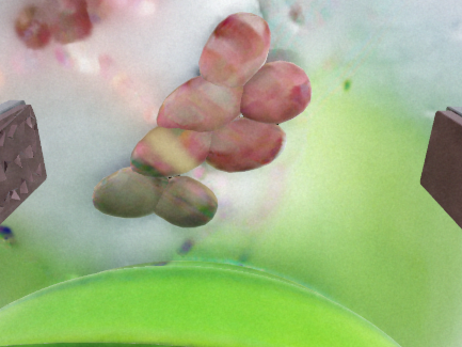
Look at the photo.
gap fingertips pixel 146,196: 93 mm.
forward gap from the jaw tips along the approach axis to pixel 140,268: 51 mm.
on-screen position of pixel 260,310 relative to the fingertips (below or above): Below.
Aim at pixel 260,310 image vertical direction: Down.
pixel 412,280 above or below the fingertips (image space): Below.
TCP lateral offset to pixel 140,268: 43 mm left.
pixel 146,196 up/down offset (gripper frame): 50 mm down.
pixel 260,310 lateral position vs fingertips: 9 mm right.
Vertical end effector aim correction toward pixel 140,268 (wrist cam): Down.
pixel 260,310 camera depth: 151 mm.
